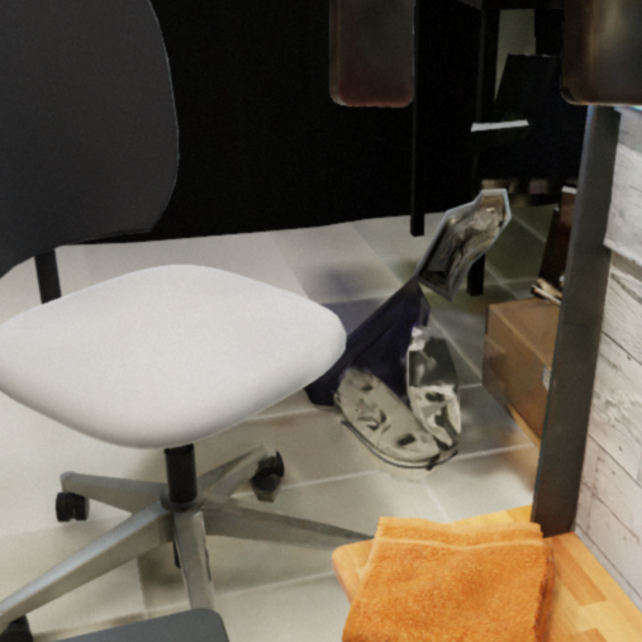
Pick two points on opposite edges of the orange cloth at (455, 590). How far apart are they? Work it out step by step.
Real size ≈ 18.1 cm
Endpoints: (358, 584), (552, 597)
Size in the image = √((552 - 358)² + (597 - 584)²) = 194 px
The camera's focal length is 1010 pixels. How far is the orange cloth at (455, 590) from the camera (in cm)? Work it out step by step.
Distance from the camera = focal length · real size / size in the image = 1010 · 18.1 / 194 = 94.2 cm
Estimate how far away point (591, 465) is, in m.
1.004
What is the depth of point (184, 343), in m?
1.554
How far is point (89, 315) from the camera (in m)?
1.630
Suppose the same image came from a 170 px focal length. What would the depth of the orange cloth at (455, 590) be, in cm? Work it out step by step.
Distance from the camera = focal length · real size / size in the image = 170 · 18.1 / 194 = 15.9 cm
